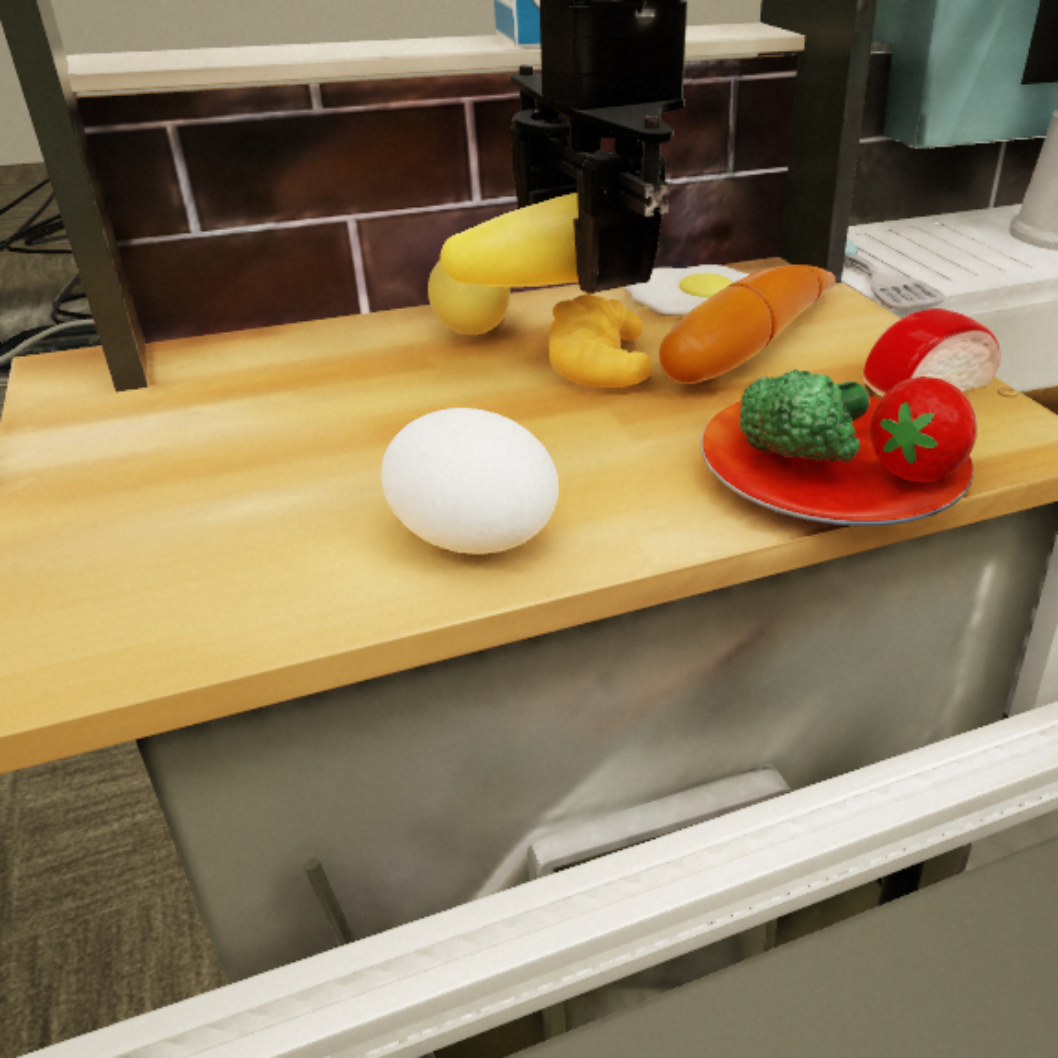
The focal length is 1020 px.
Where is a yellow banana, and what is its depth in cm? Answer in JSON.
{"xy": [529, 243], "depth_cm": 37.8}
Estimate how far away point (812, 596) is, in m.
0.374
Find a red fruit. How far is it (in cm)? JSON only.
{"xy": [911, 425], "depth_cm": 32.6}
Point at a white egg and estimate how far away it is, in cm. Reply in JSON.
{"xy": [438, 474], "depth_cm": 29.1}
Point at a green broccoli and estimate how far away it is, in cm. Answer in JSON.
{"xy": [825, 417], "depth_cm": 33.2}
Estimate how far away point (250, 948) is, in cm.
35.1
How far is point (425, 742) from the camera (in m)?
0.334
